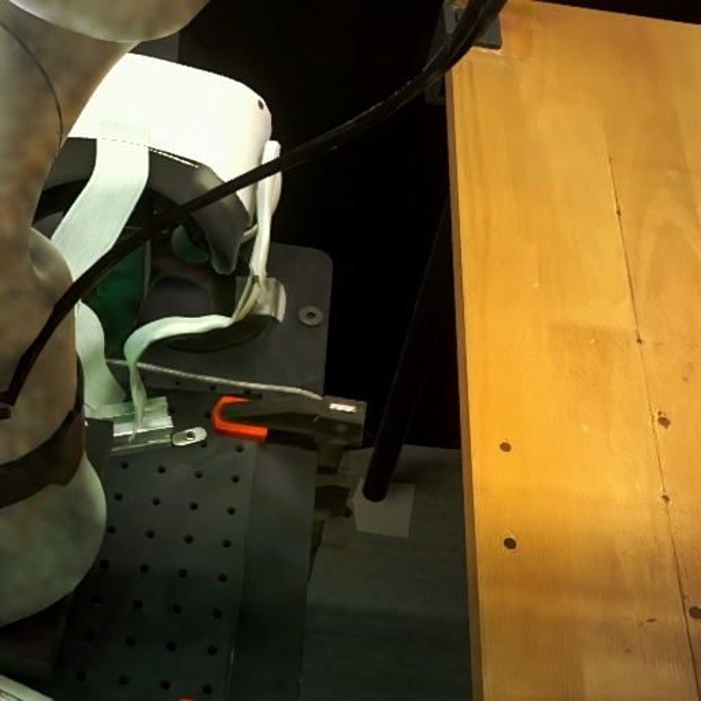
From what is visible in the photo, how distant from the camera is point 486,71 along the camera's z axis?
45.32 inches

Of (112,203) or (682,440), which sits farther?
(682,440)

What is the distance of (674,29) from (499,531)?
2.151 ft

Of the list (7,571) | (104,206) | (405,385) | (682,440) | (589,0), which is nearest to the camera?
(7,571)

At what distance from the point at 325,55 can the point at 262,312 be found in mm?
478

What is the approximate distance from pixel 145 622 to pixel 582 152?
596mm

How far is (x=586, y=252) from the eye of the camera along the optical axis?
101.7 cm

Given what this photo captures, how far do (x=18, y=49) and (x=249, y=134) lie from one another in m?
0.330

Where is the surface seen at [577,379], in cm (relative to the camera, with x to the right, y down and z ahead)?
(17.5, 2.3, 92.8)

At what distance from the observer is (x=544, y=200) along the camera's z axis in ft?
3.445

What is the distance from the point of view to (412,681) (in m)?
1.675

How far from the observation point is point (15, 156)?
1.455 feet

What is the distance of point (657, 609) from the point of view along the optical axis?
2.666 ft

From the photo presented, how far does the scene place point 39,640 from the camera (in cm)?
69.3

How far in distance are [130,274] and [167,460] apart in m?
0.145

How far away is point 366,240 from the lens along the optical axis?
153.9cm

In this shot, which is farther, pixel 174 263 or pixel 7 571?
pixel 174 263

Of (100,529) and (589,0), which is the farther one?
(589,0)

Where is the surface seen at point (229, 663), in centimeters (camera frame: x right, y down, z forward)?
(-7.5, 19.4, 74.7)

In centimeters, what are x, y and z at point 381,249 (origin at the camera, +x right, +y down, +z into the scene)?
(4.0, -13.0, 155.6)

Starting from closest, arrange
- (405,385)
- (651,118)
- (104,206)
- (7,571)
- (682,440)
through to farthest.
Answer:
(7,571)
(104,206)
(682,440)
(651,118)
(405,385)

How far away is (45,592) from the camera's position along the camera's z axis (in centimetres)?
70.0

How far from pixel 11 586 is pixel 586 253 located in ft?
1.836
